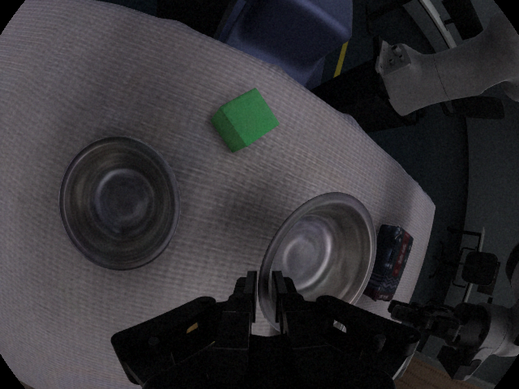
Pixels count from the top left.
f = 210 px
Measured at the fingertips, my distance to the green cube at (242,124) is 157 mm.
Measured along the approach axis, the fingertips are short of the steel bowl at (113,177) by 63 mm.
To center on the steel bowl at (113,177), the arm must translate left.
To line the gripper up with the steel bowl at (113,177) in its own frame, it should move 170 mm to the left and 83 mm up.
